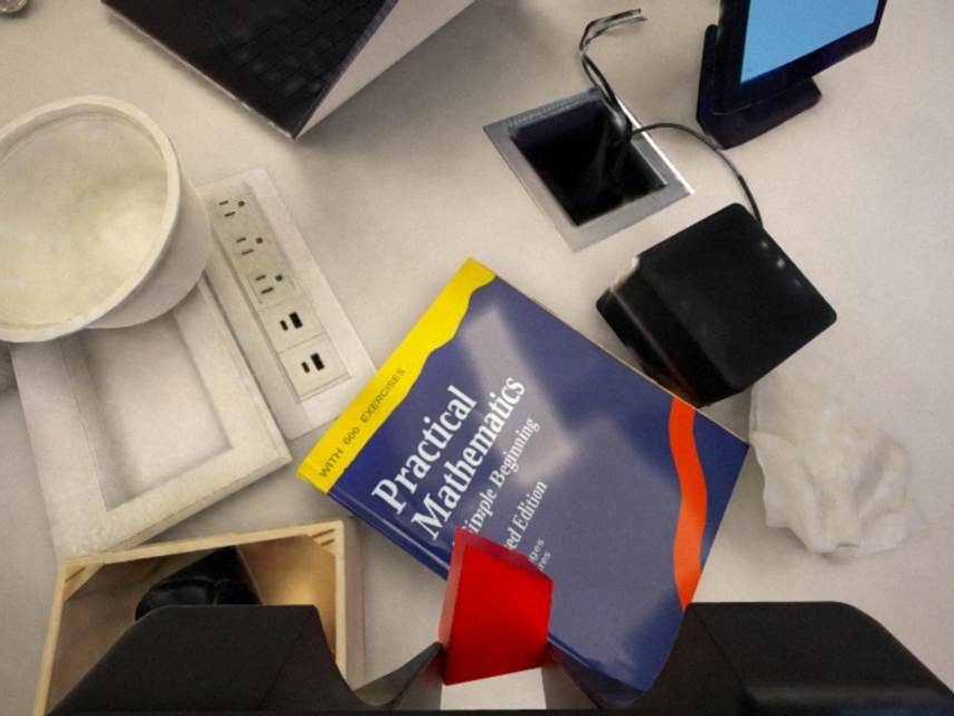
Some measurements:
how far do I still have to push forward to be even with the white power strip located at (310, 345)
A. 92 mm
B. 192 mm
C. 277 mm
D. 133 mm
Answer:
B
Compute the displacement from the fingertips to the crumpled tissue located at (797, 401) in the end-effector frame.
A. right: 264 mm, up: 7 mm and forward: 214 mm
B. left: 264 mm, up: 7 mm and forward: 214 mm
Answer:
A
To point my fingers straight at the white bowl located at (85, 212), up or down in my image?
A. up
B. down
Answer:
A
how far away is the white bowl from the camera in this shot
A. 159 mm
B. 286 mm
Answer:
B
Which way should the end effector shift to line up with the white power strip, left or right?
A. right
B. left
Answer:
B
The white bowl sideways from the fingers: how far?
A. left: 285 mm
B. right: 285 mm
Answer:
A
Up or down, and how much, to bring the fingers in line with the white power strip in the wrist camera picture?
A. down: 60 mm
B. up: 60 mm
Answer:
B
